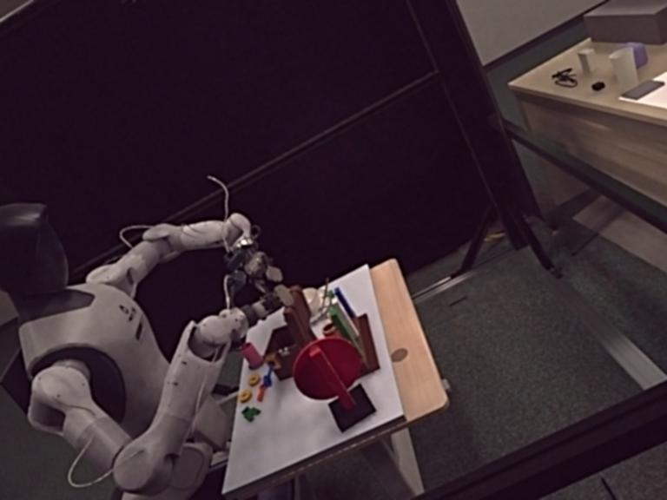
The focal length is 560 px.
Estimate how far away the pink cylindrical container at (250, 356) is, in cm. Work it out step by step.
Physical size ≈ 9.4 cm
Edges: (245, 343), (259, 368)
Size in the image = sqrt((259 - 245)^2 + (368 - 343)^2) = 29 px
Depth = focal length * physical size / size in the image = 560 * 9.4 / 29 = 181.5 cm
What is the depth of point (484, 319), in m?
2.487
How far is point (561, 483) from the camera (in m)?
0.626
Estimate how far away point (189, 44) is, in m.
2.634
